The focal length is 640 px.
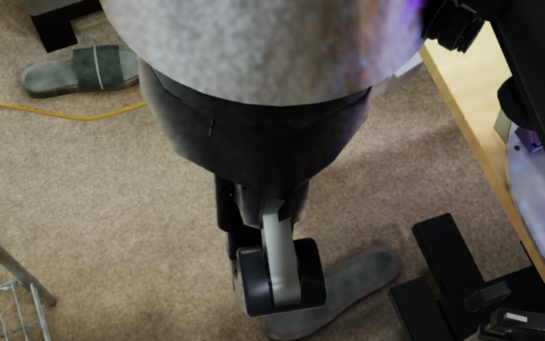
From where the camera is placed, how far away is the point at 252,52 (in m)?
0.123

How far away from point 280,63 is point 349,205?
1.243 m

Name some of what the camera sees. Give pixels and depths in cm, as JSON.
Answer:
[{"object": "wire rack", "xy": [13, 266], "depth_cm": 101.3}, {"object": "grey slide sandal", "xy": [92, 76], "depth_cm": 140.7}]

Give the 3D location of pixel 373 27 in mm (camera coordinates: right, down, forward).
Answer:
(19, -27, 122)

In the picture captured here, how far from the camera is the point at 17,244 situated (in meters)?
1.288

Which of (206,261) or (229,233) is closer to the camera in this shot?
(229,233)

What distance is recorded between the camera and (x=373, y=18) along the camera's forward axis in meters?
0.119

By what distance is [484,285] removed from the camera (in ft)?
3.889

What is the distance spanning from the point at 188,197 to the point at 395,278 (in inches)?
18.15

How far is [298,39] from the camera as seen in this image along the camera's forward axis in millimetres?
119

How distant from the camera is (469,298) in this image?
0.548 metres

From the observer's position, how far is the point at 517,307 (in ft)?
3.835

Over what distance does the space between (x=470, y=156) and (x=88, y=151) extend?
2.769 feet

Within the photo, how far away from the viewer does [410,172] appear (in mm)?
1394

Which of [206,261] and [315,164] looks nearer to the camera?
[315,164]

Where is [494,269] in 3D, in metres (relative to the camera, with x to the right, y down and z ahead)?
(0.457, 0.203, 1.305)

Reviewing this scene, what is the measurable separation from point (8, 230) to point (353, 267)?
0.707 meters

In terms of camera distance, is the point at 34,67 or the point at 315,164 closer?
the point at 315,164
